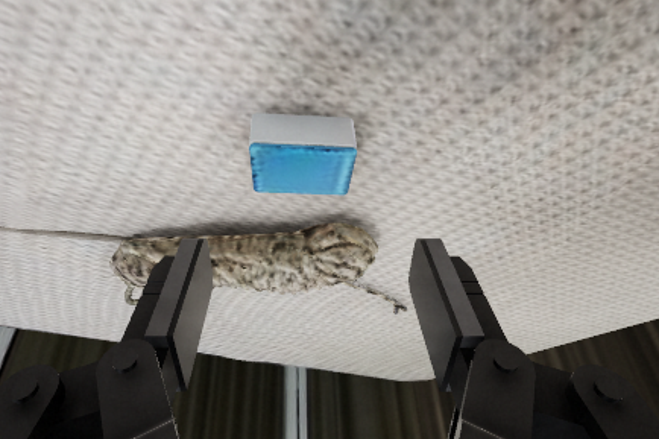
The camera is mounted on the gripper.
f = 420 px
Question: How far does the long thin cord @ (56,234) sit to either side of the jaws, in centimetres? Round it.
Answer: Left: 15 cm.

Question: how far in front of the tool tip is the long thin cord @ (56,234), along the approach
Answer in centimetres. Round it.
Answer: 9 cm.

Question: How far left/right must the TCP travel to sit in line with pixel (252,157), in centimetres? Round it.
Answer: Left: 2 cm.

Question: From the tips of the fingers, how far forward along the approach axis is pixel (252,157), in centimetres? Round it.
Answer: 5 cm.

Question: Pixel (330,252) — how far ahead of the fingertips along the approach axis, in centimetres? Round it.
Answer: 8 cm.

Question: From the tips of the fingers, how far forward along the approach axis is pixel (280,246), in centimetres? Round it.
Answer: 8 cm.

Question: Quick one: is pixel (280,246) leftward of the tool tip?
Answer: Yes.

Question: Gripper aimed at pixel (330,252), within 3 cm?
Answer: No.

